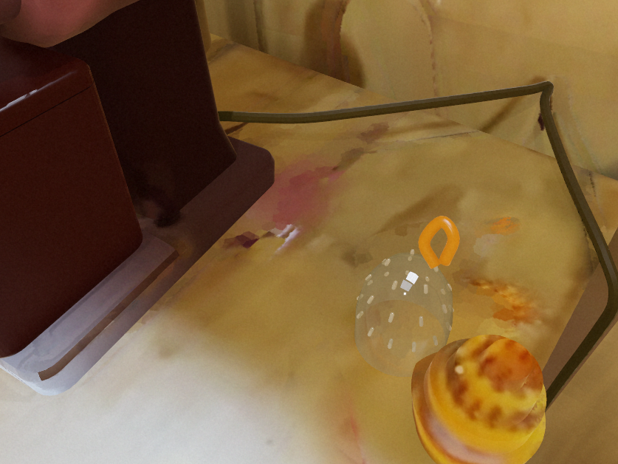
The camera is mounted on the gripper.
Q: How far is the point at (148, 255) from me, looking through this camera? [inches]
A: 10.6
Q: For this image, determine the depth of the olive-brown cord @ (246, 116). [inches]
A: 13.0
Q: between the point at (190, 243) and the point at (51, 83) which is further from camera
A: point at (190, 243)
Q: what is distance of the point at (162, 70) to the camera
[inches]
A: 10.3
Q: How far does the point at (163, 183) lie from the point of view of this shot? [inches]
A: 11.3
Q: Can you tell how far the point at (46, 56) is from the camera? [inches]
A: 8.2
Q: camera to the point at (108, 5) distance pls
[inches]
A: 8.5
